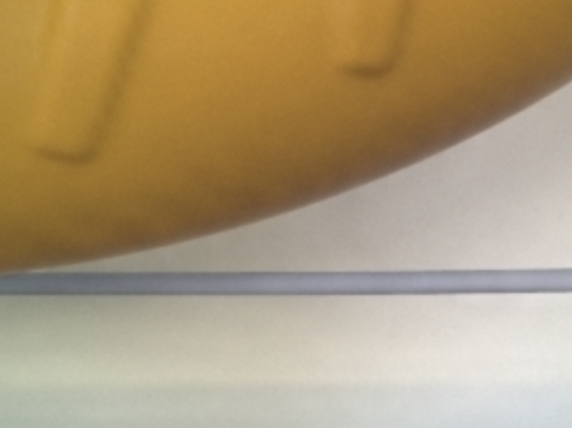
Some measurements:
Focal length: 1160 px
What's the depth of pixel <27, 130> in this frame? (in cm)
10.5 cm

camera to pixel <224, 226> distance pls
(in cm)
11.9 cm

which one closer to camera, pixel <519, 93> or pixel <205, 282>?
pixel <519, 93>

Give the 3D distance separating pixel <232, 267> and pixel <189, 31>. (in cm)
6.7 cm

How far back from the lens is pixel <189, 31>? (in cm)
10.4 cm

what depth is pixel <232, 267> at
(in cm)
16.6 cm

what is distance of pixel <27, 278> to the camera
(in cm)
16.6 cm

